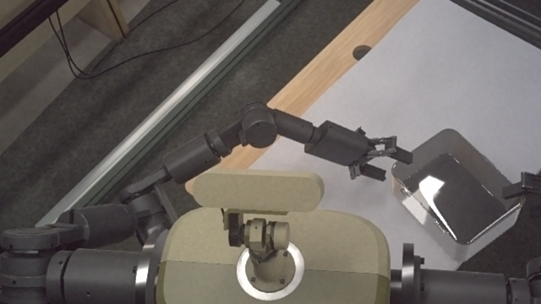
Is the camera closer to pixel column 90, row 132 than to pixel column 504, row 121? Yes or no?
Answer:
no
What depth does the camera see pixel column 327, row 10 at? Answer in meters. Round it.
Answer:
about 2.9 meters
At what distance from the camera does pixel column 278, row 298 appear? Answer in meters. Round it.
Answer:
about 1.0 meters
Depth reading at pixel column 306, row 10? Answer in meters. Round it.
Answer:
about 2.9 meters
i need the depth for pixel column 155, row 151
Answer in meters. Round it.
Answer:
about 2.6 meters
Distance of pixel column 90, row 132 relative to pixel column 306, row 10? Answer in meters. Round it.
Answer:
about 0.9 meters
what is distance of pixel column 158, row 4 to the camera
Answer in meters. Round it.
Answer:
about 3.0 meters
